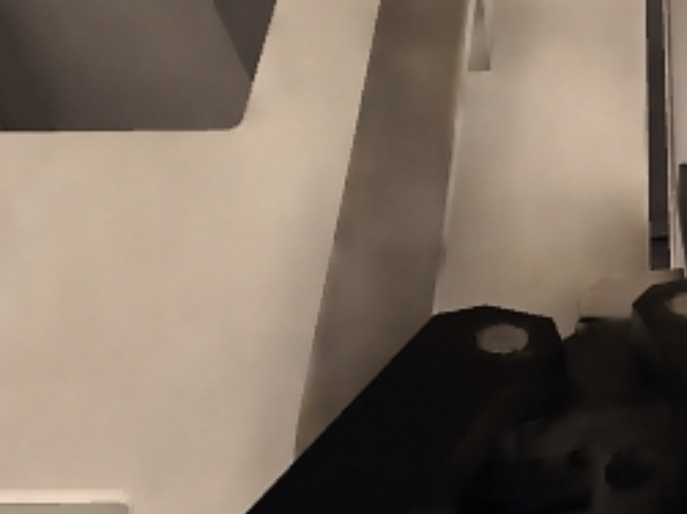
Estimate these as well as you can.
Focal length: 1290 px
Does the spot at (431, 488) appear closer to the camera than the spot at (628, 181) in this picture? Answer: yes
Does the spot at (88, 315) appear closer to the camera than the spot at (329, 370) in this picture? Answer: no
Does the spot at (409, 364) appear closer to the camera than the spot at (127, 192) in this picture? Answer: yes
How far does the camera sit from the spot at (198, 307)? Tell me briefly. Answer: Somewhere near 18.4 cm.
